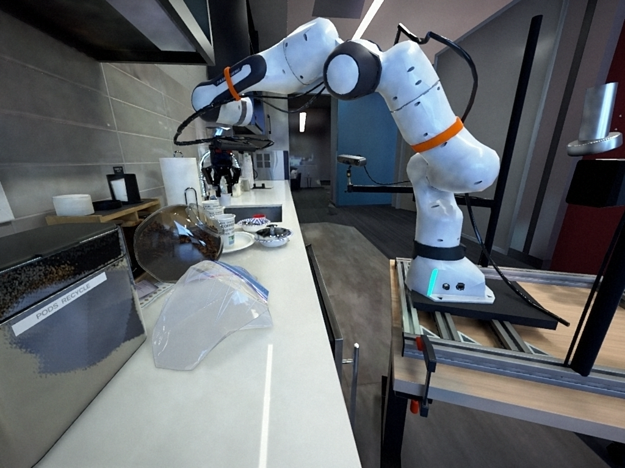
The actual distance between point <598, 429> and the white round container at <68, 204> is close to 1.078 m.
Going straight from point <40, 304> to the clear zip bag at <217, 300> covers 0.206 m.
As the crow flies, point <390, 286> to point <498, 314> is 0.296 m.
